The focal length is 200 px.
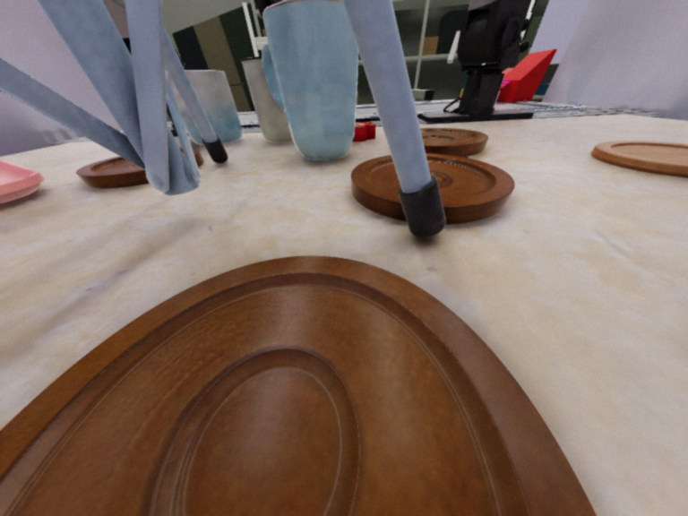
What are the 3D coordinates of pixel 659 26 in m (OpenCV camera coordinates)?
(0.581, -0.426, 0.366)

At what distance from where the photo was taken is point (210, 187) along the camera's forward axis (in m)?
0.180

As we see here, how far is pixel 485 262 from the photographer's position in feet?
0.295

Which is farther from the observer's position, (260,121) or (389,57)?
(260,121)

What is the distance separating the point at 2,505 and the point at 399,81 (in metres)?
0.132

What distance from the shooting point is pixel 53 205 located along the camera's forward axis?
0.545 ft

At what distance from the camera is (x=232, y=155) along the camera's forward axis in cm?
27.0

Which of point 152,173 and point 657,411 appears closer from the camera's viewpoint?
point 657,411

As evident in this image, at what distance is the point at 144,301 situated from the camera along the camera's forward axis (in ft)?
0.271

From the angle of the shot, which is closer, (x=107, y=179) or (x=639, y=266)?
(x=639, y=266)

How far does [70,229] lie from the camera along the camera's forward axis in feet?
0.436

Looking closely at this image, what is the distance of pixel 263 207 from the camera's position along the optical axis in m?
0.144

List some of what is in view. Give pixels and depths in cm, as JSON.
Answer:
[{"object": "blue music stand", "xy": [152, 53], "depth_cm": 7.2}, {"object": "red angular block", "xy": [518, 89], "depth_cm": 59.1}, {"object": "wooden coaster", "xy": [647, 151], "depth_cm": 17.9}]

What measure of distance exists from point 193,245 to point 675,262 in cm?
22.7

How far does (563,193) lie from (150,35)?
0.232 m

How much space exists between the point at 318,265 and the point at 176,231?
10.9cm

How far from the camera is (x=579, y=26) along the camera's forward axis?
0.497 m

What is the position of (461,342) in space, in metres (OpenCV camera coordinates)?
(0.030, 0.021, 0.050)
